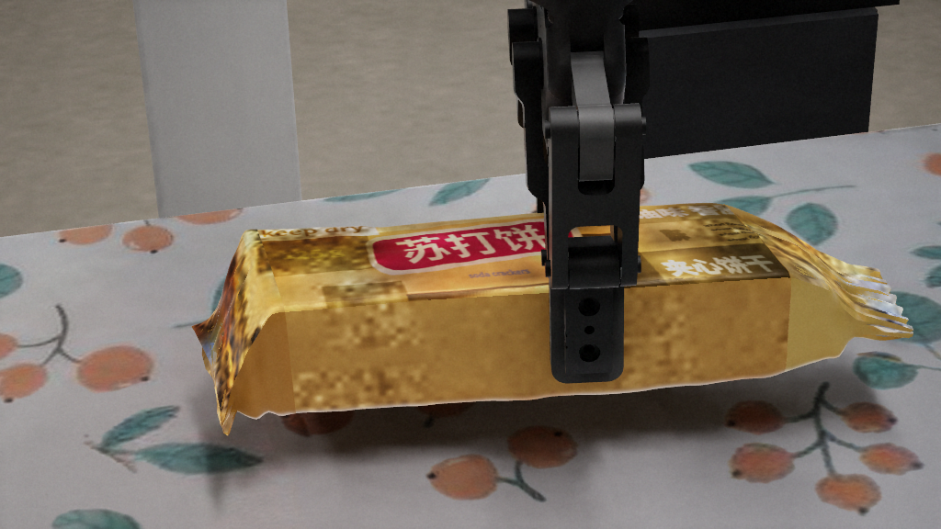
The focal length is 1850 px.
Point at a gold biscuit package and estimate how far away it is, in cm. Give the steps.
Position in the image: (455, 311)
Endpoints: (196, 336), (862, 266)
Size in pixels = sqrt((862 - 196)**2 + (336 - 266)**2) = 670 px
True size ~ 21.7 cm
Distance from the camera = focal length * true size / size in pixels = 1850 * 21.7 / 670 = 59.9 cm
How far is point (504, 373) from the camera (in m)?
0.575
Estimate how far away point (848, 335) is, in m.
0.585
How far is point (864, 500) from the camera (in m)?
0.569
